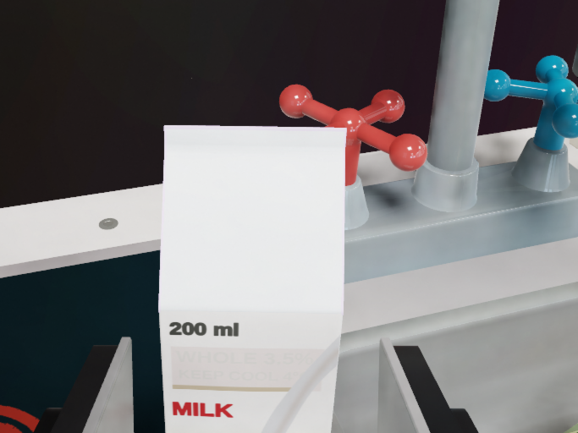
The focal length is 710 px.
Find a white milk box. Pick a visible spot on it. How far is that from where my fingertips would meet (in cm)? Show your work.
Where the fingertips would meet: pixel (255, 405), depth ~ 14.9 cm
White milk box: pixel (227, 377), depth ~ 14.9 cm
Forward = object depth - fingertip depth = 14.9 - 14.9 = 0.0 cm
Right of the fingertips ~ -0.6 cm
Down from the fingertips ~ -0.6 cm
Total distance = sqrt(forward**2 + right**2 + down**2) = sqrt(0.0**2 + (-0.6)**2 + (-0.6)**2) = 0.8 cm
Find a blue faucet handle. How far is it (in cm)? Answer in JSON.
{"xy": [565, 125], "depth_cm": 24.5}
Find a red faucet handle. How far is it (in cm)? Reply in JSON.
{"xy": [402, 154], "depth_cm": 22.9}
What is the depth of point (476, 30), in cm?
23.6
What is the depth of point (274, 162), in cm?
14.4
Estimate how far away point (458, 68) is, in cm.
24.3
